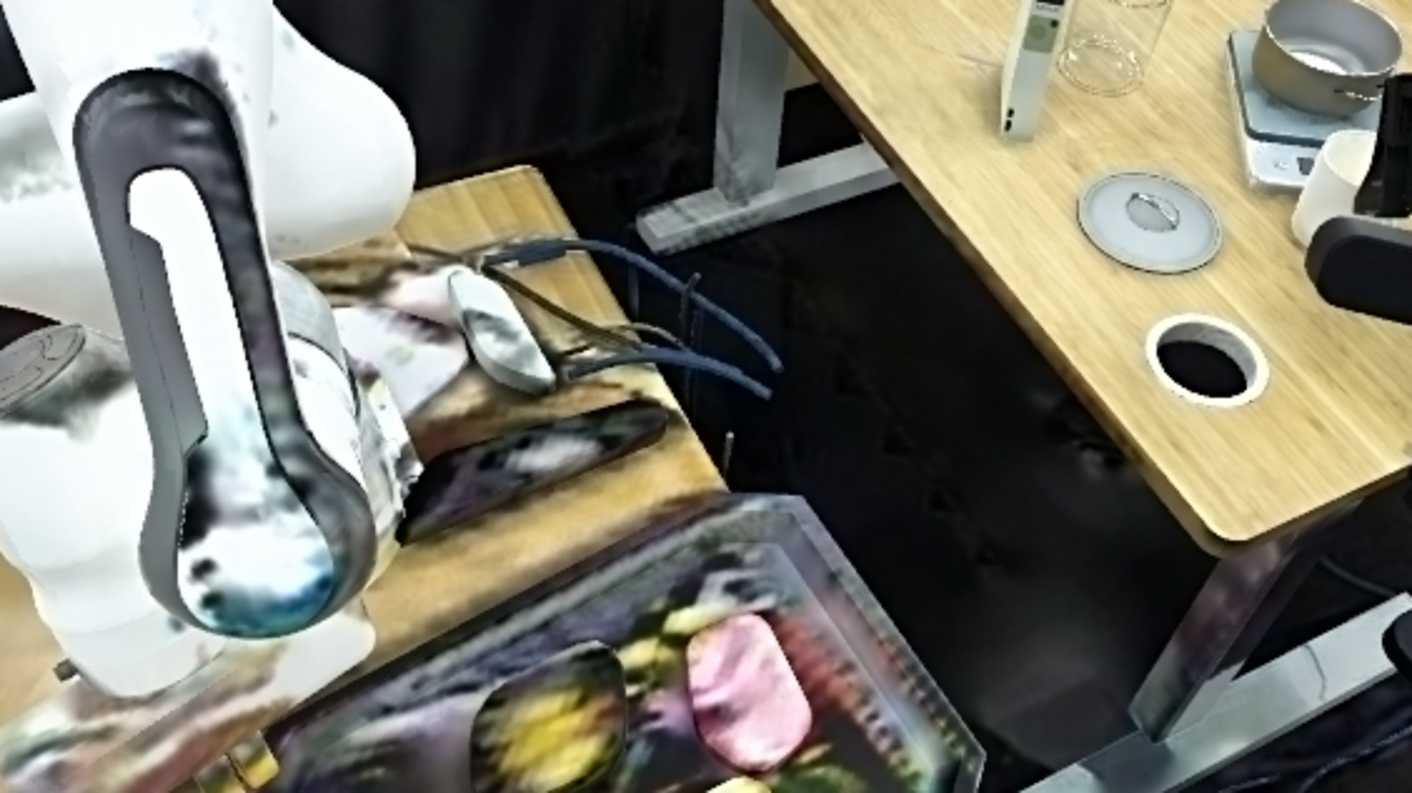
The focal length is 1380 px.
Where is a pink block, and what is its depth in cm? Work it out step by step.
Location: (734, 724)
Edge pixels: (706, 628), (777, 770)
Apparent span = √((777 − 706)² + (770 − 628)²) = 159 px
True span ≈ 10.8 cm
Distance from the camera = focal length × true span ÷ apparent span = 1380 × 10.8 ÷ 159 = 93.7 cm
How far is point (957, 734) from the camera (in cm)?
90.1
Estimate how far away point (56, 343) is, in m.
0.585
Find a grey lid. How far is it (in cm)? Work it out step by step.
Location: (1157, 203)
Edge pixels: (1079, 198), (1221, 245)
Apparent span = √((1221 − 1079)² + (245 − 198)²) = 150 px
True span ≈ 12.1 cm
Distance from the camera = focal length × true span ÷ apparent span = 1380 × 12.1 ÷ 150 = 111.3 cm
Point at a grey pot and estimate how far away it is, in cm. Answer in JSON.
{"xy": [1323, 31], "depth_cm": 126.7}
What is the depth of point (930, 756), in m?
0.905
